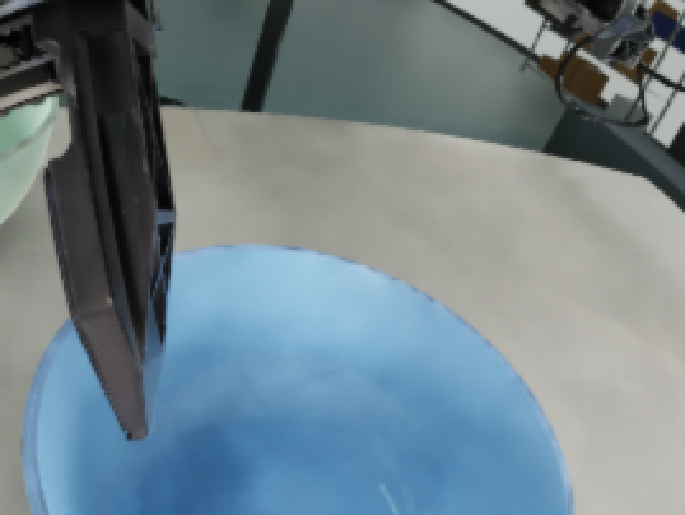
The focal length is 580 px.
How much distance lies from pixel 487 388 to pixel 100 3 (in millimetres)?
142

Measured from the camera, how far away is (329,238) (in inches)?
11.74

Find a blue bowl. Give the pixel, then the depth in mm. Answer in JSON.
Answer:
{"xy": [311, 404], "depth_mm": 187}

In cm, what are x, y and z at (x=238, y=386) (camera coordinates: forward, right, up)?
(18.1, -3.4, -4.1)

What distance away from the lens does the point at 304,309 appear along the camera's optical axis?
0.184 metres

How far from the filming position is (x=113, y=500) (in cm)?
13.4

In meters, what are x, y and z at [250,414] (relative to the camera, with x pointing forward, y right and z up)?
(0.180, -0.030, -0.050)

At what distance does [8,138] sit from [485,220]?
0.289 metres

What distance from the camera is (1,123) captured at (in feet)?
0.800

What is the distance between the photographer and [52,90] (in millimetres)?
116

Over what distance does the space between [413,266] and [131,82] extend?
0.228 m

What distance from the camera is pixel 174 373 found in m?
0.167

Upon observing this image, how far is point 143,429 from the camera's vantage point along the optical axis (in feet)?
0.318

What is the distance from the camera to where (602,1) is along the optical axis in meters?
0.310
